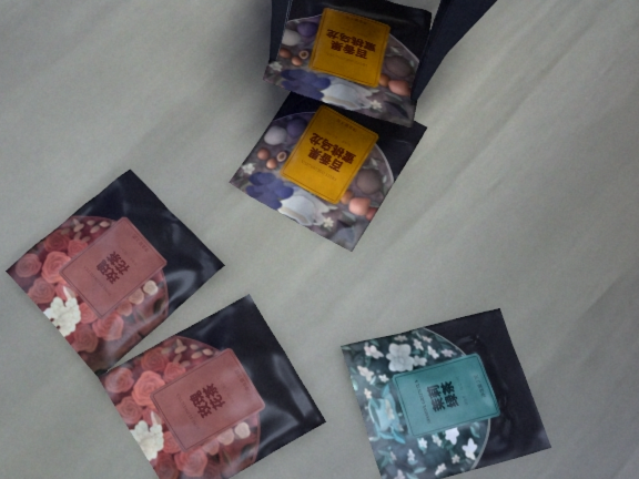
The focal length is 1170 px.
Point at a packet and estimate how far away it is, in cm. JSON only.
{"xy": [429, 391], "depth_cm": 61.8}
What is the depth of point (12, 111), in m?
0.681
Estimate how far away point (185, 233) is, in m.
0.651
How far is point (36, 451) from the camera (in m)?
0.610
